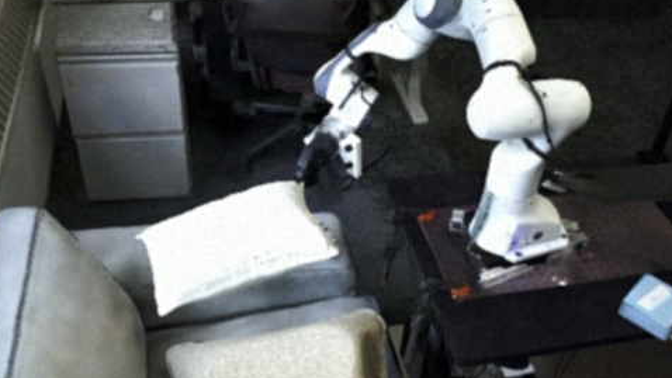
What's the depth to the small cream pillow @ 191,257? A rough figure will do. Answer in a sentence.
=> The small cream pillow @ 191,257 appears at a camera distance of 1.7 meters.
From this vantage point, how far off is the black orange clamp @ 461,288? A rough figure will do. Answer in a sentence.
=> The black orange clamp @ 461,288 has a depth from the camera of 1.6 meters.
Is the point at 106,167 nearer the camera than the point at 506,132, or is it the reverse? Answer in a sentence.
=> Depth-wise, of the point at 106,167 and the point at 506,132, the nearer is the point at 506,132.
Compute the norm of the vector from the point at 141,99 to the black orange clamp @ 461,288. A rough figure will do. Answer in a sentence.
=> The distance of the point at 141,99 from the black orange clamp @ 461,288 is about 1.5 meters.
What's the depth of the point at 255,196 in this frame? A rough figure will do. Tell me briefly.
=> The point at 255,196 is at a depth of 1.8 meters.
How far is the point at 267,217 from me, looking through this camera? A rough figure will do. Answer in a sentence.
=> The point at 267,217 appears at a camera distance of 1.7 meters.
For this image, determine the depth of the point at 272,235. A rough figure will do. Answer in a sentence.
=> The camera sees the point at 272,235 at a depth of 1.7 meters.
